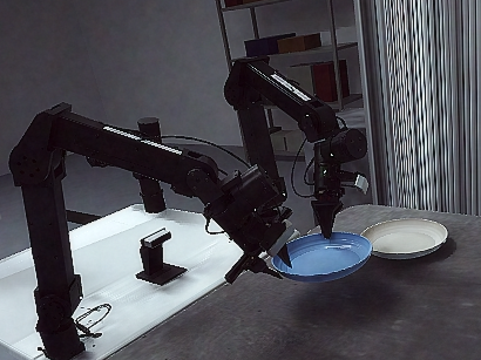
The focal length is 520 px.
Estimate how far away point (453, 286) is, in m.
1.00
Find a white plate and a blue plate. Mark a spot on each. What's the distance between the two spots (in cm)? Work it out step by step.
White plate: pixel (407, 246), depth ≈ 118.4 cm
Blue plate: pixel (357, 250), depth ≈ 105.0 cm
Difference in the image plane ≈ 13.0 cm
Depth difference = 118.4 - 105.0 = 13.4 cm
Straight-line distance = √(difference in the image plane² + depth difference²) = √(13.0² + 13.4²) = 18.7 cm
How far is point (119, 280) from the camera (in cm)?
123.6
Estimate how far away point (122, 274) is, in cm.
126.4
